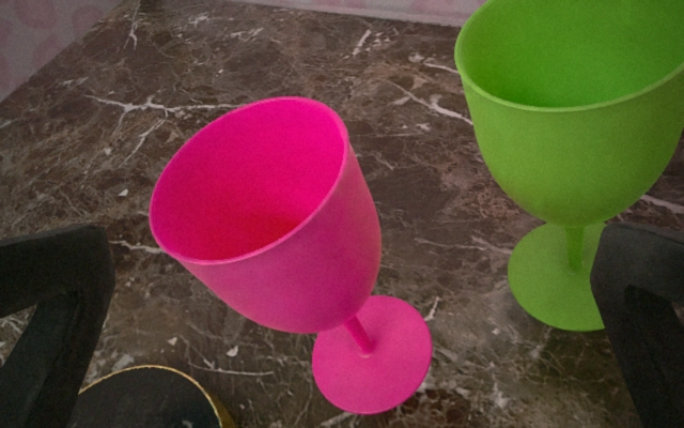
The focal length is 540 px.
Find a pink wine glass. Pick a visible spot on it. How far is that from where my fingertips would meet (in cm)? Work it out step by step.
Where the fingertips would meet: pixel (350, 255), depth ≈ 10.1 cm
Pink wine glass: pixel (313, 248), depth ≈ 18.6 cm
Forward = object depth − fingertip depth = 18.6 − 10.1 = 8.5 cm
Right of the fingertips ≈ -1.2 cm
Down from the fingertips ≈ 0.4 cm
Distance = √(forward² + right² + down²) = √(8.5² + (-1.2)² + 0.4²) = 8.6 cm
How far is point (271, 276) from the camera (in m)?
0.187
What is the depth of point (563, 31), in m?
0.233
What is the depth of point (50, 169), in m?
0.580
